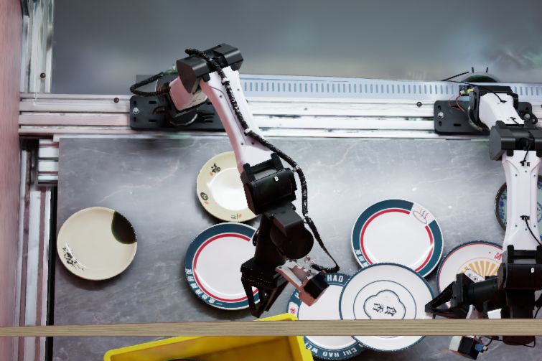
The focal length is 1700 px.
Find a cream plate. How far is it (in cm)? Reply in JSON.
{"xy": [87, 252], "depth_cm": 324.4}
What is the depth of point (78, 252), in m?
3.242
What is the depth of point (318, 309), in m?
3.247
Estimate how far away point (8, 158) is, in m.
3.126
